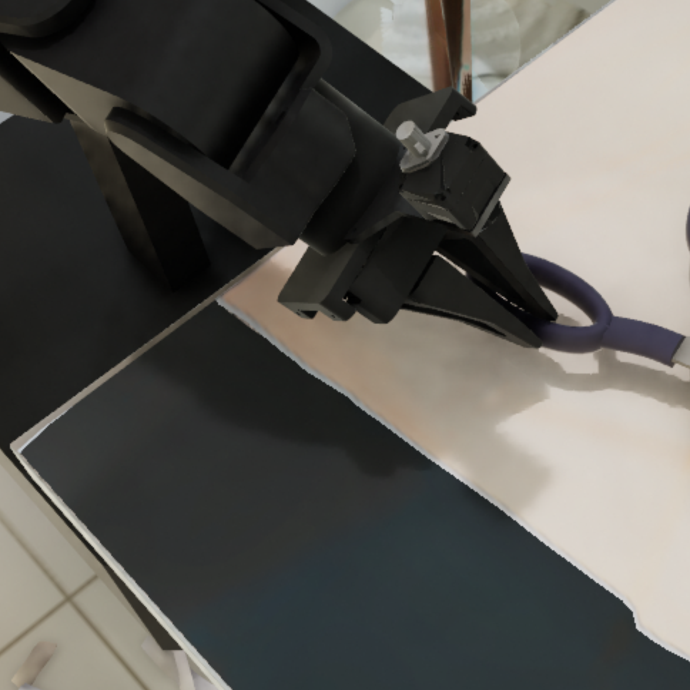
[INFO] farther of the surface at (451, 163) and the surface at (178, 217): the surface at (178, 217)
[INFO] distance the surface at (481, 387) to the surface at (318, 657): 15 cm
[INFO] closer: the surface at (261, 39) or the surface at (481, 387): the surface at (261, 39)
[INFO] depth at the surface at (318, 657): 53 cm
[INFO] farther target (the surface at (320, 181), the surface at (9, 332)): the surface at (9, 332)
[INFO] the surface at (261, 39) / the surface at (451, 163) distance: 10 cm
